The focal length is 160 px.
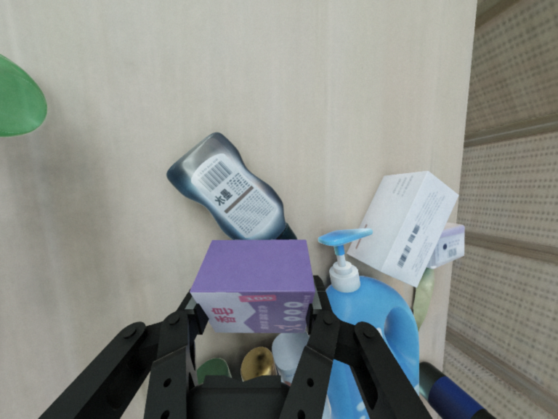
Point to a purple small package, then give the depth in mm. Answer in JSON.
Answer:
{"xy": [227, 290], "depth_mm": 89}

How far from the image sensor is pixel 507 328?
2.068ft

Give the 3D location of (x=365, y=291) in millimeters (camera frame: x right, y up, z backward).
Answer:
(99, -94, -187)

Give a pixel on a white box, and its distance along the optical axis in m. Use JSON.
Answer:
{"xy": [395, 222], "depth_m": 0.188}

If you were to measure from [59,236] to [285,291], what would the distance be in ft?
0.682

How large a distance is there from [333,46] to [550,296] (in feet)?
3.485

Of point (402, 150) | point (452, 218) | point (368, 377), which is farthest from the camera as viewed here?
point (452, 218)

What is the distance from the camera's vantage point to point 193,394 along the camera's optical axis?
6.1cm

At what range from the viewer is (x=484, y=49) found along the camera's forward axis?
0.585 m

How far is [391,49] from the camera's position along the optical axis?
0.722ft

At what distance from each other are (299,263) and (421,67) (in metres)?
0.336

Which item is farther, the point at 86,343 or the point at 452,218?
the point at 452,218

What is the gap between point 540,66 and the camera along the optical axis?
1.740 feet

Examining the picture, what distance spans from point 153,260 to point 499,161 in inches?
48.20

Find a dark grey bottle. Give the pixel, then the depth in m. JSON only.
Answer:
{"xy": [221, 193], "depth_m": 0.143}

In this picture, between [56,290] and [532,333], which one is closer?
[56,290]

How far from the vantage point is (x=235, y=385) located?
0.211 ft

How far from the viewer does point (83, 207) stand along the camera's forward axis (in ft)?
0.485

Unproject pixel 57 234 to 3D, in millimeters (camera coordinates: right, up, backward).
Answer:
(-197, -22, -145)

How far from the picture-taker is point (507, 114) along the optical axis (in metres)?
0.653
